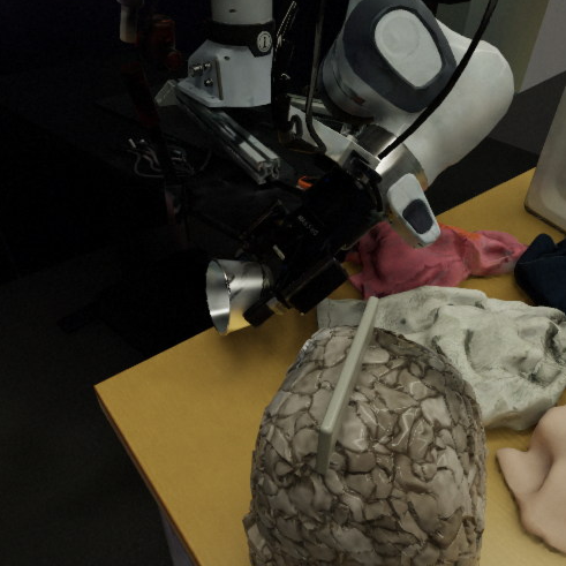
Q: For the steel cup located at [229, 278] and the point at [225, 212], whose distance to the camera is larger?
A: point at [225, 212]
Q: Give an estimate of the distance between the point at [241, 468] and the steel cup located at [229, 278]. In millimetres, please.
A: 173
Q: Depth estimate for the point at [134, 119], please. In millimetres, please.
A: 946
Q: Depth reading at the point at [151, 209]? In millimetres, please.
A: 2015
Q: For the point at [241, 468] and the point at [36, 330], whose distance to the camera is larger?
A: point at [36, 330]
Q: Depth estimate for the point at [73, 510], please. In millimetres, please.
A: 1117
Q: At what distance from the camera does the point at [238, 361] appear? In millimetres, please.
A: 520
